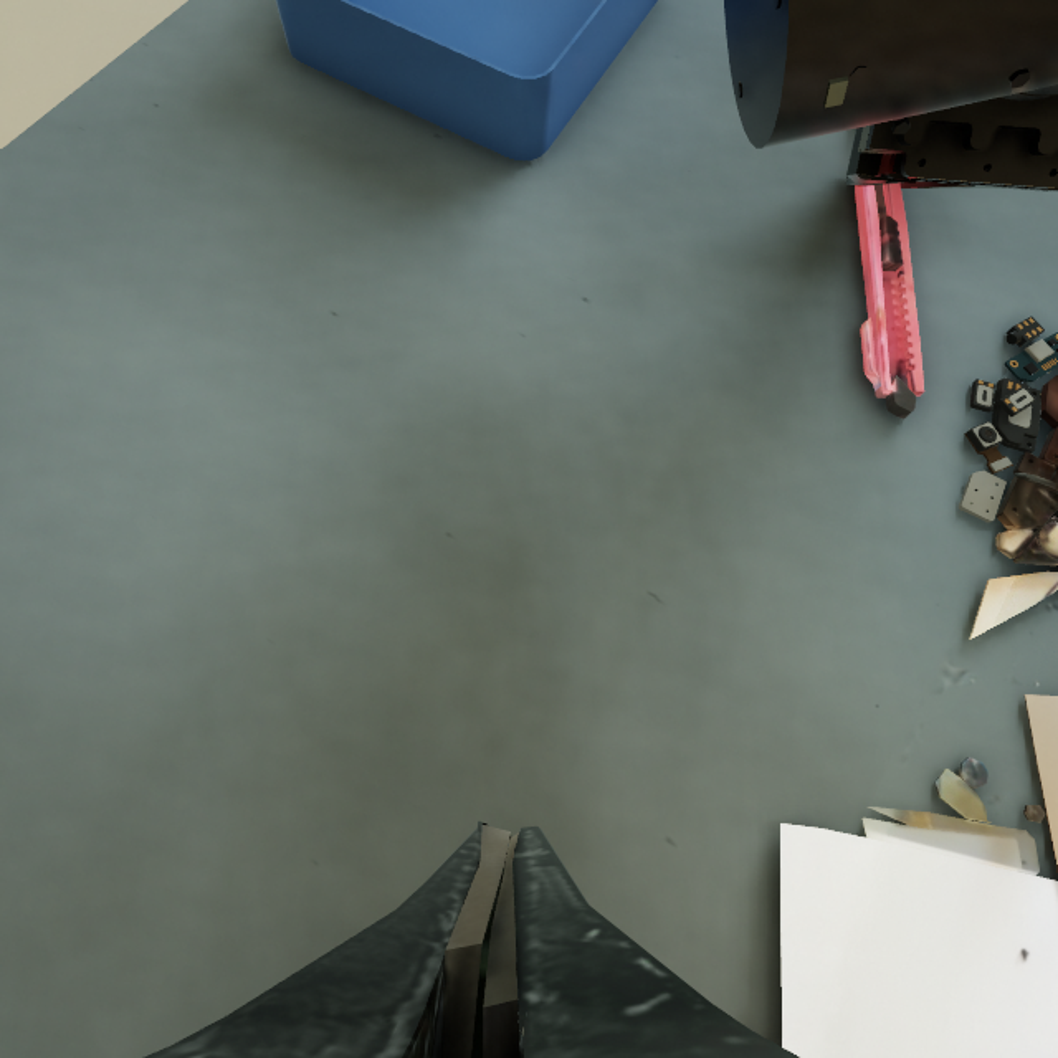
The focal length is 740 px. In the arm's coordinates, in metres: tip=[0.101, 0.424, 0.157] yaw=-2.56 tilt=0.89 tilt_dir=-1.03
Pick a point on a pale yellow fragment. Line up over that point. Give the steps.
Pale yellow fragment: pixel (953, 797)
Where the gripper would land: (498, 814)
Offset right in the picture ≈ 0.140 m
Offset up in the picture ≈ 0.004 m
Picture right, in the arm's axes = (cos(yaw), sin(yaw)) = (cos(-2.56), sin(-2.56)) = (-0.836, -0.549)
Picture up, in the arm's axes = (-sin(yaw), cos(yaw)) = (0.549, -0.836)
Move = offset right · picture right + offset up · picture up = 0.140 · (-0.836, -0.549) + 0.004 · (0.549, -0.836) = (-0.115, -0.080) m
Target = tip + move = (0.101, 0.424) + (-0.115, -0.080) = (-0.014, 0.344) m
Distance to move = √((-0.115)² + (-0.080)²) = 0.140 m
Lined up before the move (within 0.02 m)? 0.140 ≥ 0.02, so no
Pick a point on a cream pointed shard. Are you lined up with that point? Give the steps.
Cream pointed shard: pixel (1030, 586)
Where the gripper would land: (498, 814)
Offset right in the picture ≈ 0.181 m
Offset up in the picture ≈ 0.071 m
Picture right, in the arm's axes = (cos(yaw), sin(yaw)) = (cos(-2.56), sin(-2.56)) = (-0.836, -0.549)
Picture up, in the arm's axes = (-sin(yaw), cos(yaw)) = (0.549, -0.836)
Move = offset right · picture right + offset up · picture up = 0.181 · (-0.836, -0.549) + 0.071 · (0.549, -0.836) = (-0.112, -0.159) m
Target = tip + move = (0.101, 0.424) + (-0.112, -0.159) = (-0.011, 0.265) m
Distance to move = √((-0.112)² + (-0.159)²) = 0.194 m
Lined up (within 0.02 m)? 0.194 ≥ 0.02, so no
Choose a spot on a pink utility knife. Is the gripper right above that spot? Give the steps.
Pink utility knife: pixel (901, 356)
Where the gripper would land: (498, 814)
Offset right in the picture ≈ 0.152 m
Offset up in the picture ≈ 0.162 m
Picture right, in the arm's axes = (cos(yaw), sin(yaw)) = (cos(-2.56), sin(-2.56)) = (-0.836, -0.549)
Picture up, in the arm's axes = (-sin(yaw), cos(yaw)) = (0.549, -0.836)
Move = offset right · picture right + offset up · picture up = 0.152 · (-0.836, -0.549) + 0.162 · (0.549, -0.836) = (-0.038, -0.219) m
Target = tip + move = (0.101, 0.424) + (-0.038, -0.219) = (0.063, 0.205) m
Distance to move = √((-0.038)² + (-0.219)²) = 0.222 m
Lined up (within 0.02 m)? 0.222 ≥ 0.02, so no
